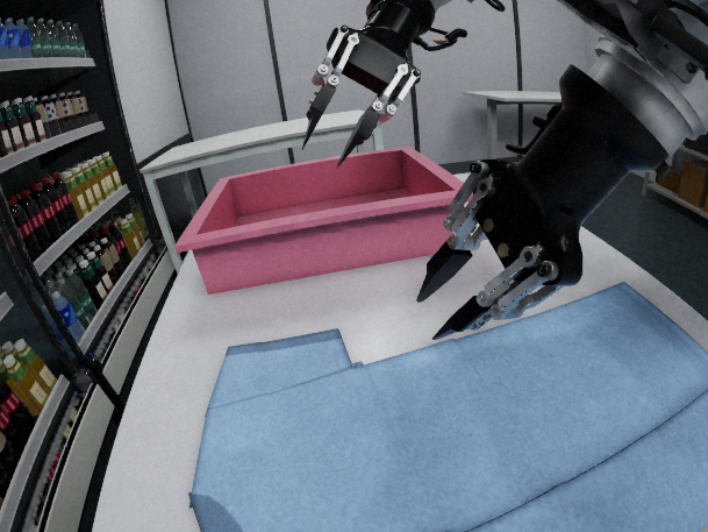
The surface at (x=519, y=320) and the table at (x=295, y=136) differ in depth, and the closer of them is the surface at (x=519, y=320).
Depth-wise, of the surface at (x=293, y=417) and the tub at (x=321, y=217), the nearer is the surface at (x=293, y=417).
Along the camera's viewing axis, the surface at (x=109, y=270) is 129 cm out.
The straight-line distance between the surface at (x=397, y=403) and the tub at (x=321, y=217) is 21 cm.
